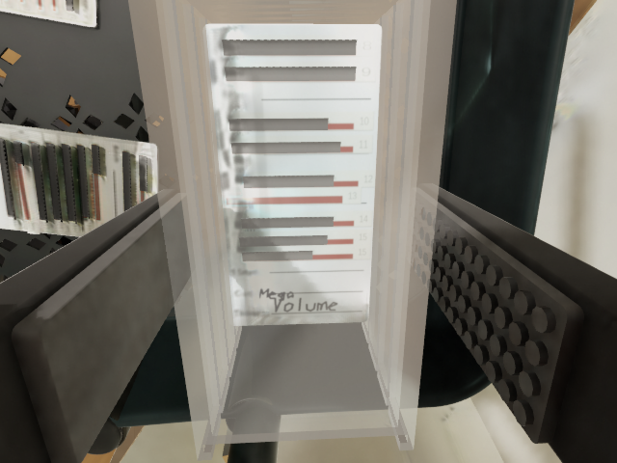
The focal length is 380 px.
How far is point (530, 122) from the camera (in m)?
0.123
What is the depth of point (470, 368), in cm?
16.3
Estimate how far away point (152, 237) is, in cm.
7.3
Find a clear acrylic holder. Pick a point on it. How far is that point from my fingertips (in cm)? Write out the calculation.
Where the fingertips would meet: at (300, 220), depth ≈ 10.9 cm
Clear acrylic holder: at (247, 146), depth ≈ 7.4 cm
Ahead = object depth - fingertip depth = 7.4 - 10.9 = -3.5 cm
Right of the fingertips ≈ -0.9 cm
Down from the fingertips ≈ -1.3 cm
Distance = sqrt(ahead^2 + right^2 + down^2) = sqrt((-3.5)^2 + (-0.9)^2 + (-1.3)^2) = 3.8 cm
